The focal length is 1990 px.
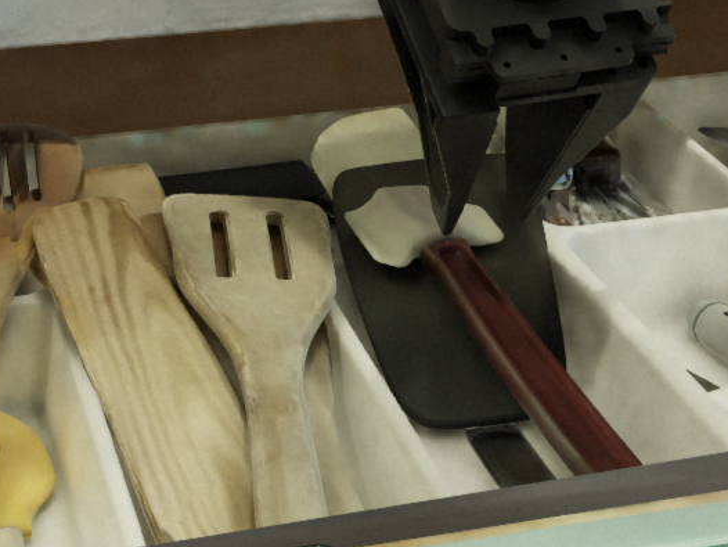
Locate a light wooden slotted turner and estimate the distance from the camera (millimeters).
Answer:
[260,335], 654 millimeters

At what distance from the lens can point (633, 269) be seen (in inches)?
30.45

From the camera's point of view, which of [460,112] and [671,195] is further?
[671,195]

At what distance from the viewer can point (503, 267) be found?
2.427 feet

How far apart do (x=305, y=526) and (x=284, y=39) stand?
0.540m

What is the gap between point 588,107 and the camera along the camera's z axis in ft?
2.148

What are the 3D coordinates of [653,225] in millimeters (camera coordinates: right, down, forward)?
(113, -19, 770)

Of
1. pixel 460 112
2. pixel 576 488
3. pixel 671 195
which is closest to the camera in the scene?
pixel 576 488

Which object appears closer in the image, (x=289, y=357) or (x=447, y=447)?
(x=289, y=357)

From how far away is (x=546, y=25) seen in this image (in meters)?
0.626

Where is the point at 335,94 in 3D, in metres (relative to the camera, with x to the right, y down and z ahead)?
(-0.014, -0.086, 0.967)

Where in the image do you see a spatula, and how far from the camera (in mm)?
(404,209), 744 mm

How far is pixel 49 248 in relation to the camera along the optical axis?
711 mm

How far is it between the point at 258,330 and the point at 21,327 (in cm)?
10.5

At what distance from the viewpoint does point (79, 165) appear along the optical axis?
2.517 ft

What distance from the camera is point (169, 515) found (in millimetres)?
598

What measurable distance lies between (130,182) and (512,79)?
207mm

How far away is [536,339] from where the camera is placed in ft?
2.271
